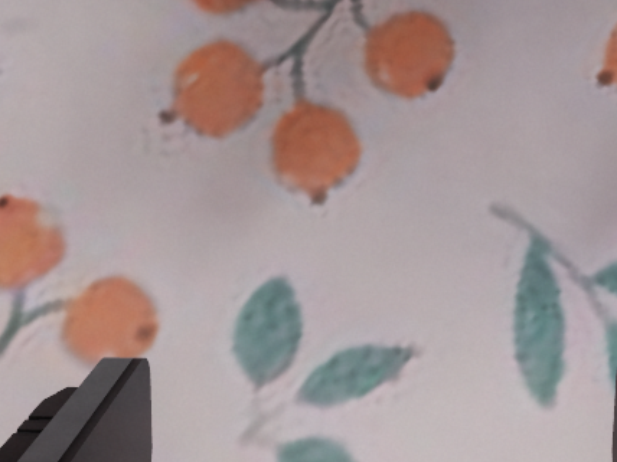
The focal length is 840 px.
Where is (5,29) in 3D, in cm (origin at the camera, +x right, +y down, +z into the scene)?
(-6.9, -4.7, 19.8)

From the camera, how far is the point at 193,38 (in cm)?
19.5

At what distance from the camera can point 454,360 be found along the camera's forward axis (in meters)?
0.21

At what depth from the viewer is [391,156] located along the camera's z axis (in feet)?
0.65

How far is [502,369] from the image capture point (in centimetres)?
20.9

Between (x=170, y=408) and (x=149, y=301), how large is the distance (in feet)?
0.09

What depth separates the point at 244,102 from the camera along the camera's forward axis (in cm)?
19.8

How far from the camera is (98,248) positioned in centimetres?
20.9

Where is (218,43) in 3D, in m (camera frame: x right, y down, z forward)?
(-0.021, -0.044, 0.195)

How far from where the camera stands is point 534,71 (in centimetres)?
19.1

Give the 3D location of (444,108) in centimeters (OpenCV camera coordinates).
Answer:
(3.2, -2.9, 19.5)

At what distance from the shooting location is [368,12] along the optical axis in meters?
0.19

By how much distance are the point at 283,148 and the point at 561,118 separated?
0.218ft

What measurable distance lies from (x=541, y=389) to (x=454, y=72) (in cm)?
8.2

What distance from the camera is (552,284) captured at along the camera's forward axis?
20.3 centimetres
